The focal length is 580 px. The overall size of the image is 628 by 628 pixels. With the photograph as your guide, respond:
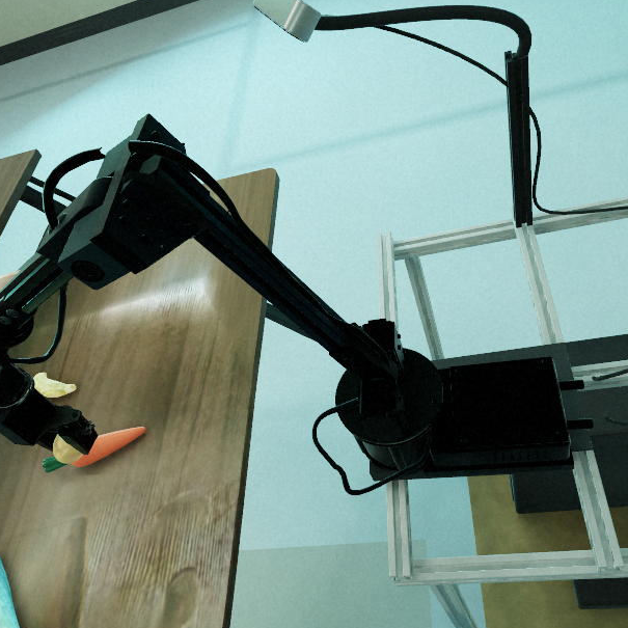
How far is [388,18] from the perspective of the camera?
53.5 centimetres

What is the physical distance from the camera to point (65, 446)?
0.615m

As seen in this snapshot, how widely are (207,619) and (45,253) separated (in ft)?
1.241

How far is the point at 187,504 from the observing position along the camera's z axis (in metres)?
0.633

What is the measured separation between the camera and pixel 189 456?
671mm

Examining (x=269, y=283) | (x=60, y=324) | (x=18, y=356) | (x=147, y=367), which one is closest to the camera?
(x=269, y=283)

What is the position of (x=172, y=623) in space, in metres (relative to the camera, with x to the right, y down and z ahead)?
(-0.137, 0.301, 0.559)

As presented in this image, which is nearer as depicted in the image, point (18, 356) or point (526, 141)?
point (526, 141)

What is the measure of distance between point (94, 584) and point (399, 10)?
25.40 inches

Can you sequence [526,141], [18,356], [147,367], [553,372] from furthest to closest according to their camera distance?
[18,356] > [147,367] > [526,141] > [553,372]

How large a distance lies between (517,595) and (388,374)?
0.694m

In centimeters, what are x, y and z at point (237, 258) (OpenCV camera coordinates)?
(-5.2, -3.7, 39.4)

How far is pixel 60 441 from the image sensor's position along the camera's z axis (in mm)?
618

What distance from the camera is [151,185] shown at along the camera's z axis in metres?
0.335

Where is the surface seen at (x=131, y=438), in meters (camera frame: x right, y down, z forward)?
(-0.221, 0.151, 0.703)

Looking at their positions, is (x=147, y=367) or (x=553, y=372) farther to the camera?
(x=147, y=367)

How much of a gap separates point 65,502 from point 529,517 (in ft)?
2.548

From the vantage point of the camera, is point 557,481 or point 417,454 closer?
point 417,454

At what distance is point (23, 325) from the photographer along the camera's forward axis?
473 millimetres

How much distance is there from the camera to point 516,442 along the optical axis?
49.7 cm

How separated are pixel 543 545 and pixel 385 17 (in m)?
0.881

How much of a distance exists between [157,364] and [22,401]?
0.771 feet

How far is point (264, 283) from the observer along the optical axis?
1.351 feet
